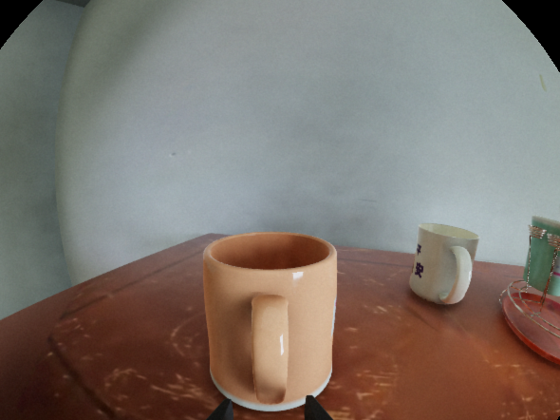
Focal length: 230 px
The white mug at x=440, y=265 — how far ahead of the fingertips along the approach axis?

13.5 centimetres ahead.

The peach mug at x=296, y=289 — how far ahead of the fingertips along the approach axis?

2.3 centimetres ahead.

The point at x=266, y=408 — how far ahead of the fingertips along the approach axis?

2.4 centimetres ahead.

The point at x=46, y=342 — how far ahead of the fingertips along the approach axis?

4.6 centimetres ahead.

The point at x=217, y=374 — how far ahead of the fingertips along the approach axis?

4.1 centimetres ahead.

